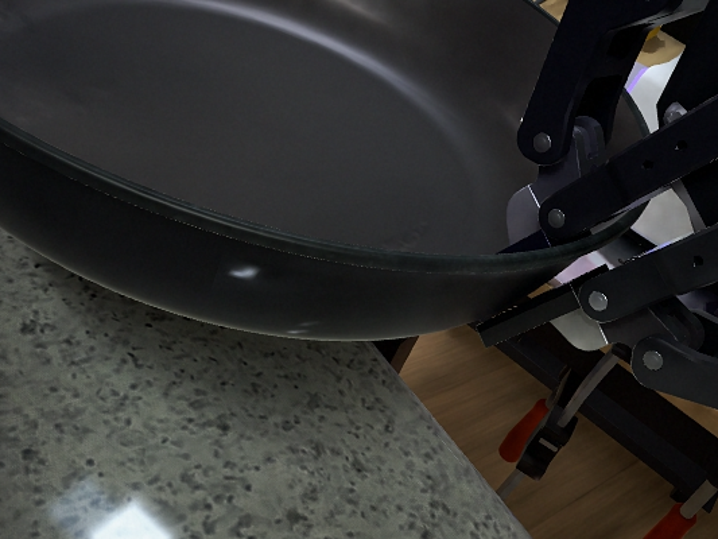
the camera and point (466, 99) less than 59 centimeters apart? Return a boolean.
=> True
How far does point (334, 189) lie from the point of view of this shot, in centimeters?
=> Around 30.0 centimeters
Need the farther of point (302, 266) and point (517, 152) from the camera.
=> Point (517, 152)
